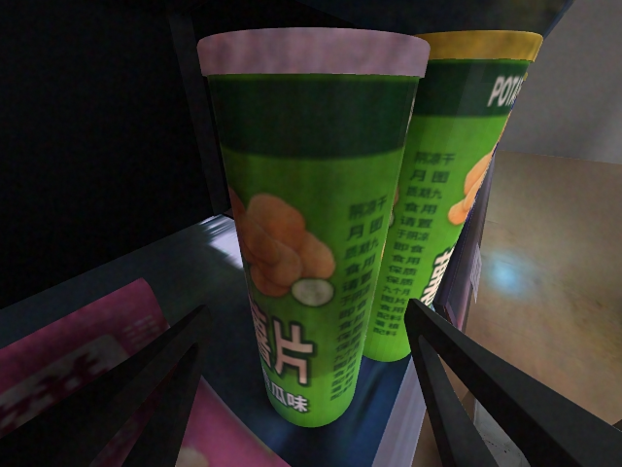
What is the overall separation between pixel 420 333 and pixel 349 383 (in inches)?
3.04

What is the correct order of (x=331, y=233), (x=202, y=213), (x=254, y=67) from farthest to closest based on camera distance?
(x=202, y=213) > (x=331, y=233) > (x=254, y=67)

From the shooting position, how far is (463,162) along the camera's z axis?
0.111m

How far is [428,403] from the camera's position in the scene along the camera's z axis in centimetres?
9.0

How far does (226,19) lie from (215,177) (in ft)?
0.710

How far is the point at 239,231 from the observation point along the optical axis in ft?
0.313

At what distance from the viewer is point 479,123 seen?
0.102m

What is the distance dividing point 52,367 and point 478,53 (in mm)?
223

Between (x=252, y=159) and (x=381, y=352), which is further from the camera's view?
(x=381, y=352)

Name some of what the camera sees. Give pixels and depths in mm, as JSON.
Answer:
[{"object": "green chip can", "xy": [296, 261], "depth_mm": 85}]

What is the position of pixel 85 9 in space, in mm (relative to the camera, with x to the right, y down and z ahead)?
(-212, -211, 225)

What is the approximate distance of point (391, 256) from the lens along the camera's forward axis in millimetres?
144

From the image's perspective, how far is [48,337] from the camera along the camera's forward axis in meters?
0.125

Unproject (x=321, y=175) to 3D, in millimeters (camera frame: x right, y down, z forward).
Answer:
(3, -16, 68)

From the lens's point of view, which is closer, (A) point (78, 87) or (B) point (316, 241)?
(B) point (316, 241)

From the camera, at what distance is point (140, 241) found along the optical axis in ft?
1.079

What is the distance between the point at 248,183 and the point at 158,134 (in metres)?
0.311

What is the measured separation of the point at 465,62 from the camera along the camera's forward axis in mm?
91
